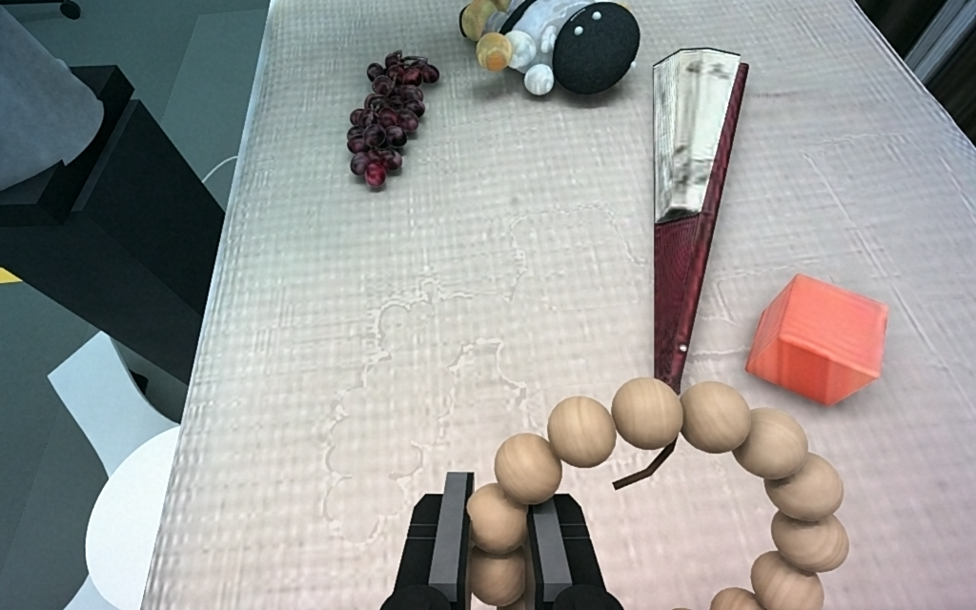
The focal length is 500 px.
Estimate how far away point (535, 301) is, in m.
0.35
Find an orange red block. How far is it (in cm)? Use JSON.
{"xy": [842, 344], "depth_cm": 27.5}
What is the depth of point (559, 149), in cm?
42.6
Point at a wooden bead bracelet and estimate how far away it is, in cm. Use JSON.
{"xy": [500, 509], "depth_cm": 10.5}
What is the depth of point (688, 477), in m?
0.29
